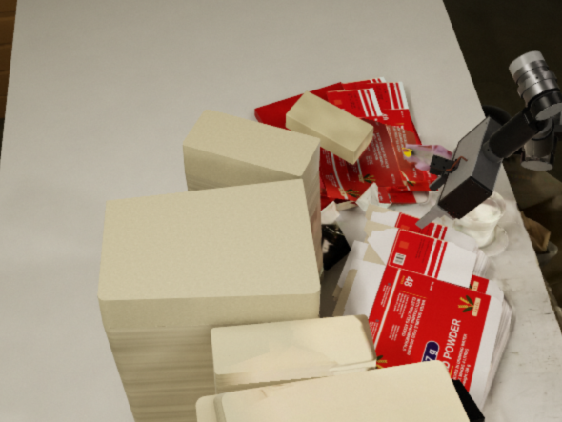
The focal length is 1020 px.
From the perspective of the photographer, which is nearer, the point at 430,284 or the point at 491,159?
the point at 491,159

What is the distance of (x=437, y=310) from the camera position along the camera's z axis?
170.1cm

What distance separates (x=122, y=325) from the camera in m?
1.409

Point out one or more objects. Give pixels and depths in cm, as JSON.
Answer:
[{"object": "flat box", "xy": [435, 232], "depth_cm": 182.4}, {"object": "beige block", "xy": [311, 110], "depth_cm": 200.8}]

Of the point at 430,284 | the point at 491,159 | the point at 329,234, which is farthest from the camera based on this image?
the point at 329,234

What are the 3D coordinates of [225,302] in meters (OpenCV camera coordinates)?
(-0.076, 0.124, 1.384)

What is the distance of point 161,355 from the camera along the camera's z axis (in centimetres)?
146.0

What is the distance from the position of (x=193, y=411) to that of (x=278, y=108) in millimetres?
801

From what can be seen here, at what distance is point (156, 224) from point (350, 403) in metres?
0.389

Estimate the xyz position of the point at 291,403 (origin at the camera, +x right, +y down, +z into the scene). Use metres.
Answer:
(0.014, 0.245, 1.299)

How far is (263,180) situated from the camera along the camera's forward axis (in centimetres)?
157.6

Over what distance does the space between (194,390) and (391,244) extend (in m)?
0.472

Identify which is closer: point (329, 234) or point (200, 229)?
point (200, 229)

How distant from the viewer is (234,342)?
4.556 ft

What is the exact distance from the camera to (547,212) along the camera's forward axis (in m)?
2.688

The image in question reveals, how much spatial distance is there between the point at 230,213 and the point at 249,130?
185 millimetres

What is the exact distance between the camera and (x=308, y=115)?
1.996 m

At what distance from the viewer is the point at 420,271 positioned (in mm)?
1756
